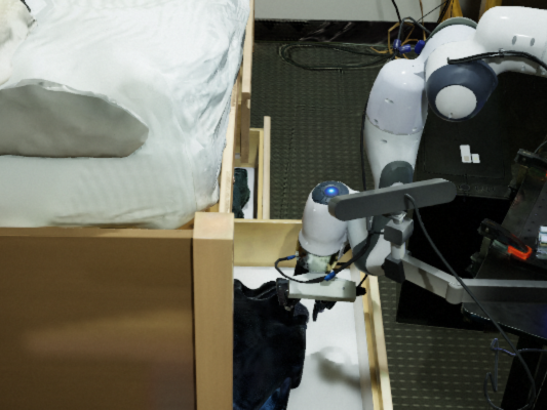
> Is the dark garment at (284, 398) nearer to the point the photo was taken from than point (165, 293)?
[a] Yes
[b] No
b
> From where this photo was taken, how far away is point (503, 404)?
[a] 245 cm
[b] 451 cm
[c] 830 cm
a
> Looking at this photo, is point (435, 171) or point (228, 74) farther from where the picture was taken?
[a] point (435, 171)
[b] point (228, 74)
a
